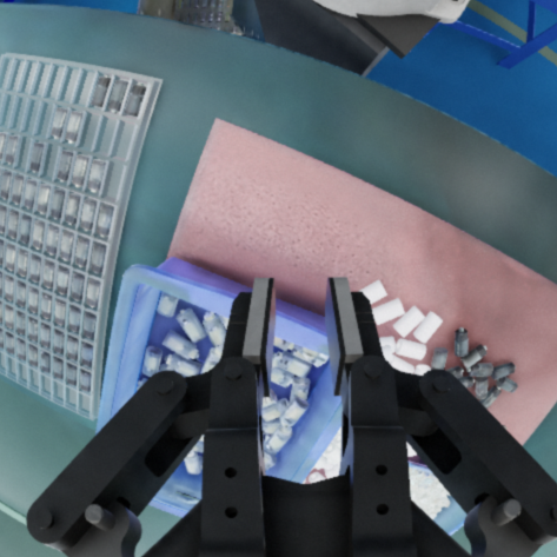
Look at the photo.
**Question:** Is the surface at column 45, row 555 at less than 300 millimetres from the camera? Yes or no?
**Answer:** No

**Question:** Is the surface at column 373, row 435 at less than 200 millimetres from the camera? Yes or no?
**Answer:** Yes

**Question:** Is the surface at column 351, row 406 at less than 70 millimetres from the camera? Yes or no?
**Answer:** No

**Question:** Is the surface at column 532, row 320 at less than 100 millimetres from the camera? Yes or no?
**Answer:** No

